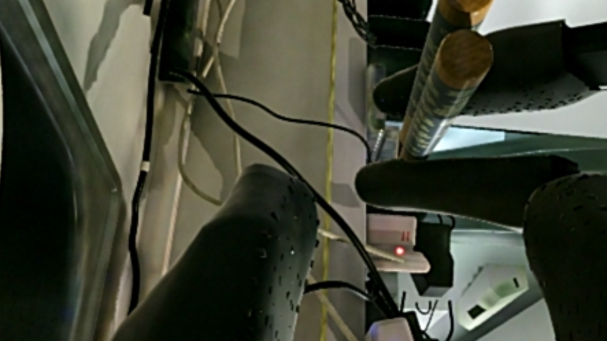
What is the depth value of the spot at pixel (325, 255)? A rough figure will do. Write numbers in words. Sixty-eight centimetres
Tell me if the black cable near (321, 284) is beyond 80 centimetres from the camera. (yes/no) No
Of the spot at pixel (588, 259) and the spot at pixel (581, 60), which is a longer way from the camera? The spot at pixel (581, 60)
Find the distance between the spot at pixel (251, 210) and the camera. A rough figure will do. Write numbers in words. Eight centimetres
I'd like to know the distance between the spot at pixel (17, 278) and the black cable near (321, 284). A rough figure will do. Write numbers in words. Twenty-five centimetres
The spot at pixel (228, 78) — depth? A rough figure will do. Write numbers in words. Eighty centimetres
